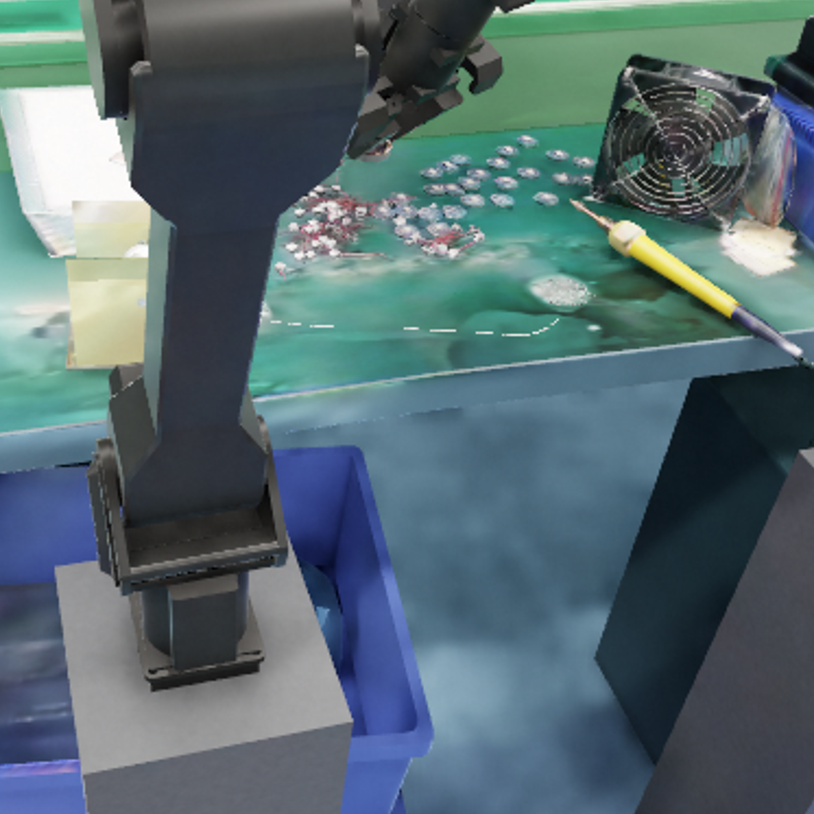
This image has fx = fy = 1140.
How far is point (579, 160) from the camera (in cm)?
107.2
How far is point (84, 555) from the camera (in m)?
1.355
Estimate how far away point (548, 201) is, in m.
1.009
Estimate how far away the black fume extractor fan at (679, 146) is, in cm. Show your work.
Actual size ≈ 13.0 cm
Edge pixels: (662, 215), (701, 65)
Apparent size = √((701 − 662)² + (215 − 65)²) = 155 px
Depth = focal length × actual size / apparent size = 1140 × 13.0 / 155 = 95.6 cm
